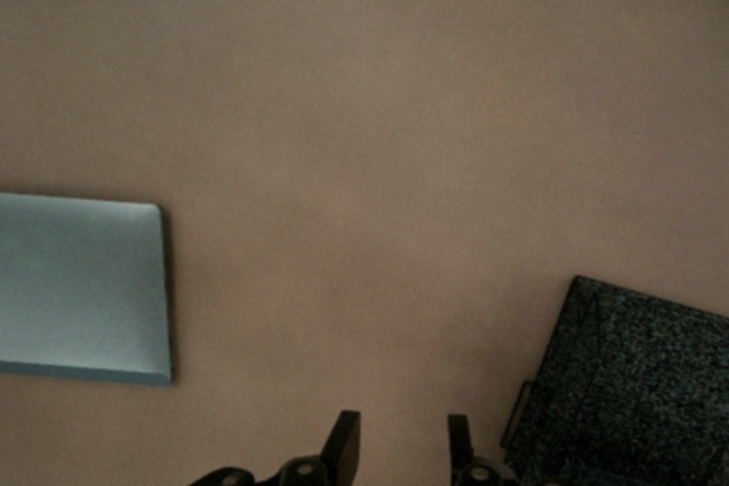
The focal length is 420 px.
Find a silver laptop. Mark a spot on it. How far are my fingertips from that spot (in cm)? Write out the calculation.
Where the fingertips would meet: at (402, 436), depth ~ 16.2 cm
Silver laptop: at (65, 288), depth ~ 47.4 cm
Ahead = object depth - fingertip depth = 47.4 - 16.2 = 31.2 cm
Right of the fingertips ~ -38.7 cm
Down from the fingertips ~ -5.9 cm
Total distance = sqrt(ahead**2 + right**2 + down**2) = sqrt(31.2**2 + (-38.7)**2 + (-5.9)**2) = 50.1 cm
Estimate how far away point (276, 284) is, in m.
0.484
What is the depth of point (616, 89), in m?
0.429
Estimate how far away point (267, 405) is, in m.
0.519
